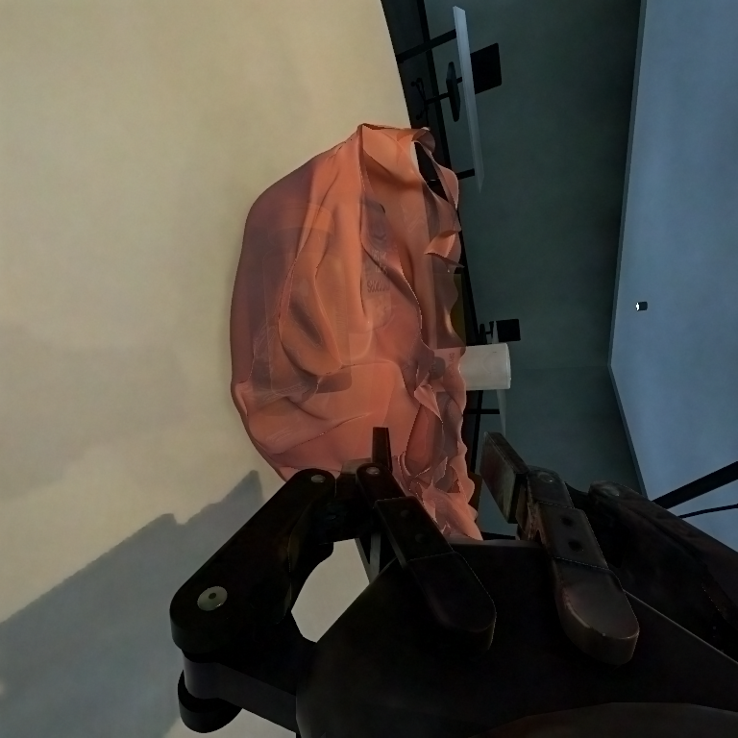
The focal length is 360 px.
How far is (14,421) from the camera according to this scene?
0.382 ft

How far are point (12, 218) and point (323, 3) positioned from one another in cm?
34.5

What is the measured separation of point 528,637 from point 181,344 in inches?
6.70

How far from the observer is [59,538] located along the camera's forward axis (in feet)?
0.408

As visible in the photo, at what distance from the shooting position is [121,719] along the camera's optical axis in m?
0.138

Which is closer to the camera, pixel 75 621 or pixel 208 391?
pixel 75 621

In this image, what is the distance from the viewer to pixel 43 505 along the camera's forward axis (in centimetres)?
12.1

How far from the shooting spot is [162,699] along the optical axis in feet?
0.500

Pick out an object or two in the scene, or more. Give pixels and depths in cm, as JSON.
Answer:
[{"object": "red plastic bag", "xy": [385, 339], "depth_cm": 19.2}]

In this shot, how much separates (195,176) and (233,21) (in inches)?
4.55

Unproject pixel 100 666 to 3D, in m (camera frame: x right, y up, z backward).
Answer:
(-0.100, -0.110, -0.133)

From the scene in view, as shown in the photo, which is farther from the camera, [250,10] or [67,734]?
[250,10]

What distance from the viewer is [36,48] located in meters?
0.128

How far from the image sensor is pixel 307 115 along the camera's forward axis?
0.282 meters

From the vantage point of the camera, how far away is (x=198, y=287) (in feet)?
0.596

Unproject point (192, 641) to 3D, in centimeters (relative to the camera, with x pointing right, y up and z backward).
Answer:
(-3.2, -4.9, -6.5)

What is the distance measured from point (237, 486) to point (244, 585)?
0.132 metres

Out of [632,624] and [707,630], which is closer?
[632,624]
